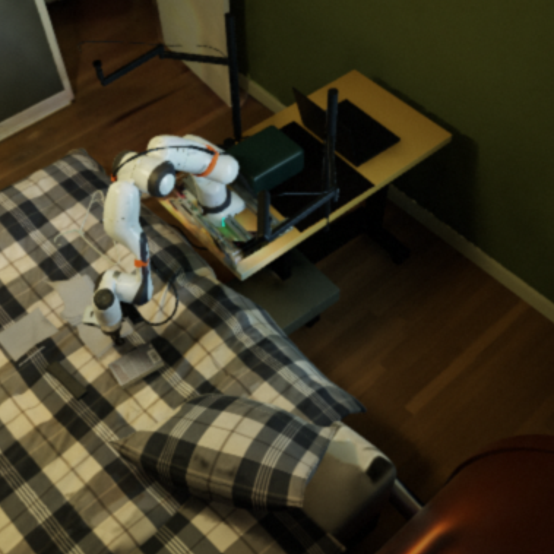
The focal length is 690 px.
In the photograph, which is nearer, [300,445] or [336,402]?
[300,445]

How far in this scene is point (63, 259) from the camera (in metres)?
2.79

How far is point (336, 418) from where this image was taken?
240.1 cm

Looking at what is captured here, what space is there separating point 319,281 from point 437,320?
62.2cm

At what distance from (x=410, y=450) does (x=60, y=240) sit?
67.58 inches

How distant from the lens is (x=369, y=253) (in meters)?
3.60

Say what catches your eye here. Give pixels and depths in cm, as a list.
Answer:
- dark elongated box (62, 376): 245.3 cm
- grey paperback (138, 364): 247.2 cm
- laptop (354, 130): 294.0 cm
- plaid pillow (257, 439): 204.5 cm
- folded cloth (15, 341): 256.0 cm

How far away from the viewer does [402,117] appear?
9.889 feet

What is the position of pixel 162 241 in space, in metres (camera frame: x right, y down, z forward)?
(-0.471, -0.145, 2.843)

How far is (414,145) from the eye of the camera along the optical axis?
290.9 cm

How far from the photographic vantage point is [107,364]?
2.50 meters

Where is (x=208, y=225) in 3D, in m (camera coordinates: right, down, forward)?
(-0.261, -0.195, 2.621)

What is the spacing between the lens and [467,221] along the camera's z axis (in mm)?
3441

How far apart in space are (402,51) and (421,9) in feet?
0.82

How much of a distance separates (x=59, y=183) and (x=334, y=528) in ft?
6.10

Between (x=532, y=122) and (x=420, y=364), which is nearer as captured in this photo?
(x=532, y=122)

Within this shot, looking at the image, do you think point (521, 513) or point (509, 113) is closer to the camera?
point (521, 513)

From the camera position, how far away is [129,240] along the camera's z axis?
2.18 metres
